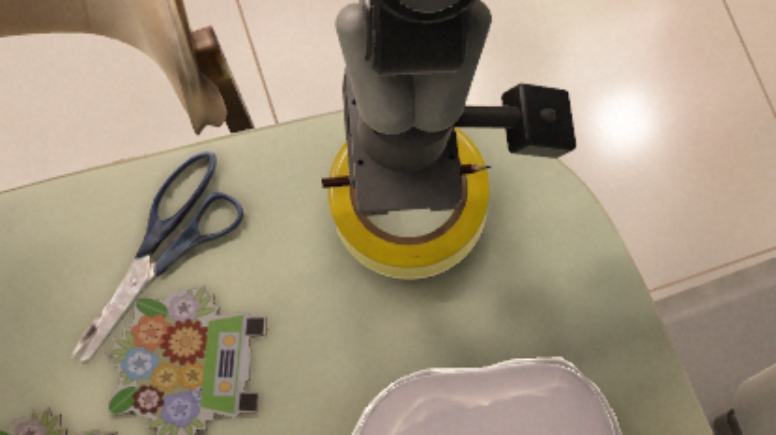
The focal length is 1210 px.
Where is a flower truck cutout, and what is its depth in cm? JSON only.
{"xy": [178, 351], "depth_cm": 87.8}
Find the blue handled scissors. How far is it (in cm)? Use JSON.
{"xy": [120, 299], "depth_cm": 88.6}
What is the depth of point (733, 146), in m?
1.733
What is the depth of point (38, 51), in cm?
174.4
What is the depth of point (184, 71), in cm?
104.7
